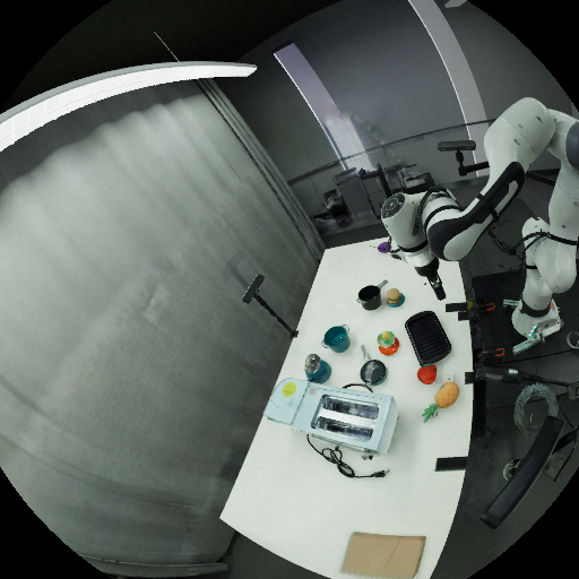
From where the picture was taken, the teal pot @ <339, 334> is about 1124 mm away.
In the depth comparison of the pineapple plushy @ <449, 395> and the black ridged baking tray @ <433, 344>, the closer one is the pineapple plushy.
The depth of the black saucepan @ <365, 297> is 1190 mm.
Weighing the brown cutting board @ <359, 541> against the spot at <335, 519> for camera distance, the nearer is the brown cutting board @ <359, 541>.
